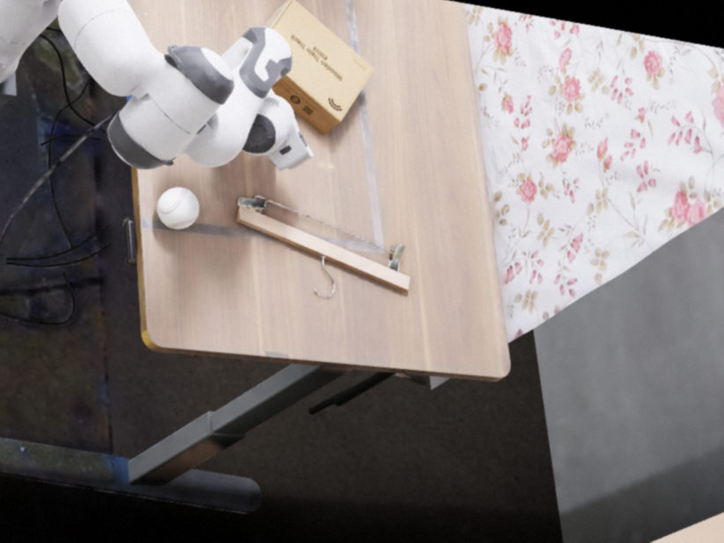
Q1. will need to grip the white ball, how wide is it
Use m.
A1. 0.07 m wide.

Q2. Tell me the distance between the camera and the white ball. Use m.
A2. Approximately 4.21 m.

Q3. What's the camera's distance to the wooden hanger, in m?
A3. Maybe 4.34 m.

